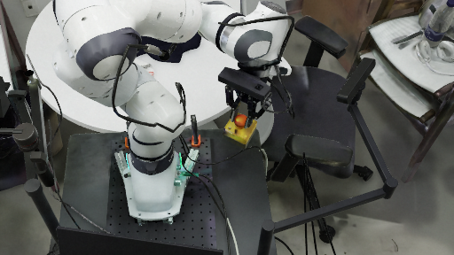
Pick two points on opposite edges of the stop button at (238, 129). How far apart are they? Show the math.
Actual size ≈ 8.1 cm
Edges: (227, 123), (252, 136)
Size in pixels = √((252 - 227)² + (136 - 123)²) = 28 px
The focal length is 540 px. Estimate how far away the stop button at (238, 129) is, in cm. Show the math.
Distance from the camera = focal length · actual size / size in pixels = 540 · 8.1 / 28 = 156.2 cm
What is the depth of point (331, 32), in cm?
228.6
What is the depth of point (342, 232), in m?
2.413
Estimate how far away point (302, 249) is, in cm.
236.0
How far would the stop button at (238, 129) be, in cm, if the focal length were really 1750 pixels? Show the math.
Distance from the camera = focal length · actual size / size in pixels = 1750 · 8.1 / 28 = 506.2 cm
